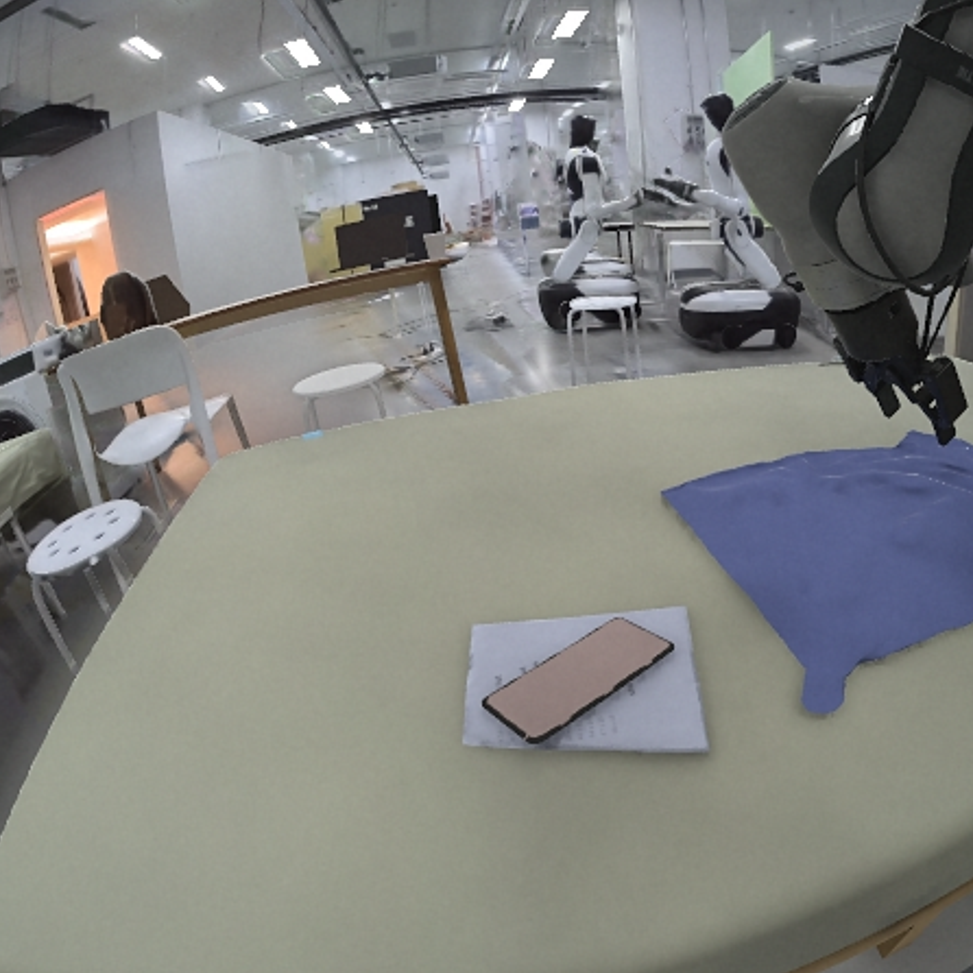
### How wide is the paper in millimetres?
208 mm

### how far is the blue cloth at [825, 590] from the phone at [574, 666] in real life
Measure in millimetres.
282 mm

### Which is the closer of the two, the blue cloth at [825, 590] or the paper?
The paper

